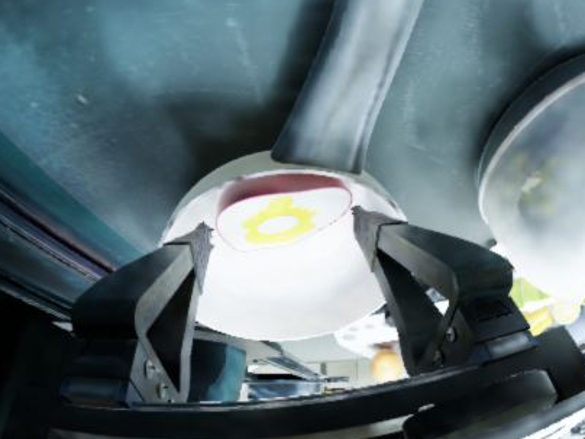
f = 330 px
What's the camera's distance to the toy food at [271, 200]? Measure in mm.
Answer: Its depth is about 113 millimeters.
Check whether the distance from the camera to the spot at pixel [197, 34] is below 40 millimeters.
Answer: no
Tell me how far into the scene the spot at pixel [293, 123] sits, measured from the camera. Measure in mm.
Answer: Maybe 103 millimeters.
